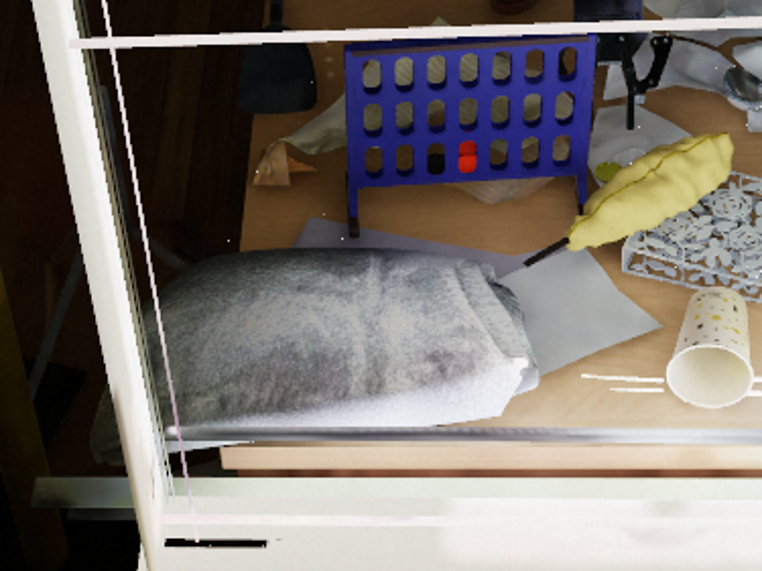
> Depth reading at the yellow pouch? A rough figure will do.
8ft.
